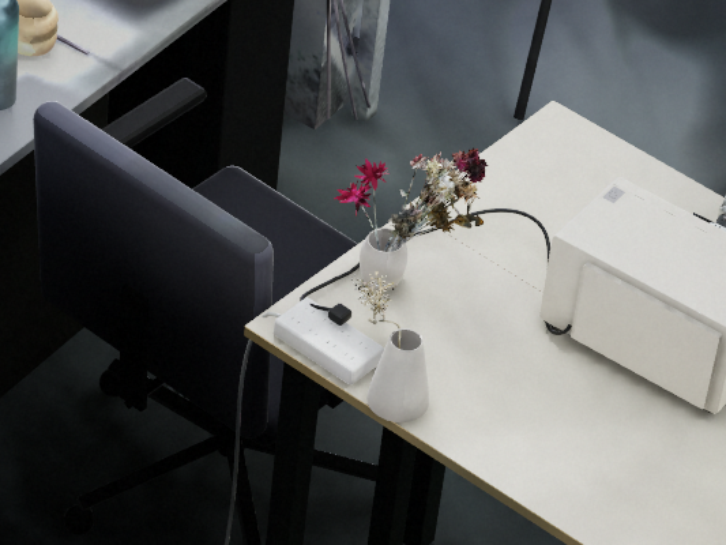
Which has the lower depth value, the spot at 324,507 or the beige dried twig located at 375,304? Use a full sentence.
Of the spot at 324,507 and the beige dried twig located at 375,304, nearest the camera position is the beige dried twig located at 375,304.
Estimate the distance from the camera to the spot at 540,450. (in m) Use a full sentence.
Measured from the camera, the spot at 540,450 is 4.41 m away.
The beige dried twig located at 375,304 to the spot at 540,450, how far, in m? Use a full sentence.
The real-world distance between the beige dried twig located at 375,304 and the spot at 540,450 is approximately 0.32 m.
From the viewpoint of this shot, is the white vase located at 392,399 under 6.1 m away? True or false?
True.
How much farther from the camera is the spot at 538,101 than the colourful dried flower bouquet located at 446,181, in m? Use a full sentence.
From the viewpoint, the spot at 538,101 is farther than the colourful dried flower bouquet located at 446,181 by approximately 1.78 m.
